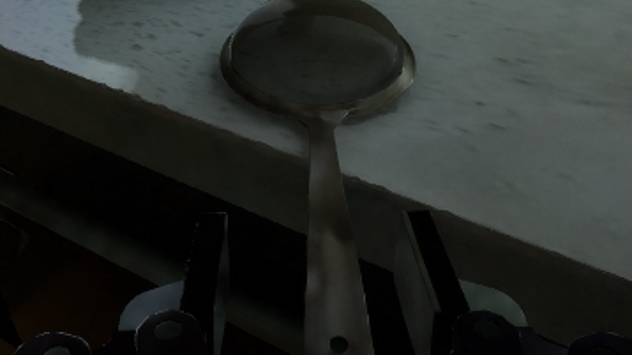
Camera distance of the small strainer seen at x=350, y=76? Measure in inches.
9.1in.
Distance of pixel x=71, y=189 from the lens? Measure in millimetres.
The camera is 339mm from pixel x=71, y=189.
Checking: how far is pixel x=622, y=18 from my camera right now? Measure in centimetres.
It's 30.1cm away.
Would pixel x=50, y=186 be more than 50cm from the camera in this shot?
No
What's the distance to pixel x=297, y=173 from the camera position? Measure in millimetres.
225mm or so.
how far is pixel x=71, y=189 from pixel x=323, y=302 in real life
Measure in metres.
~0.209m
